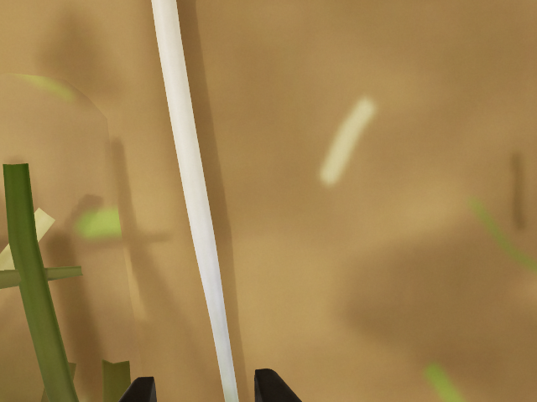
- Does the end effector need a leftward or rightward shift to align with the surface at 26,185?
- Left
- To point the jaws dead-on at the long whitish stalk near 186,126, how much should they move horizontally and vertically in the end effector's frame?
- Left 2 millimeters, up 34 millimeters
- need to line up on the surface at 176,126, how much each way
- Left 4 millimeters, up 34 millimeters
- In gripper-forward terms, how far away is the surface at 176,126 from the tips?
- 41 millimeters
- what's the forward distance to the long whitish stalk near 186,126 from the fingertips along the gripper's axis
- 40 millimeters
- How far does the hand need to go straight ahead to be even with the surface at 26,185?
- 30 millimeters
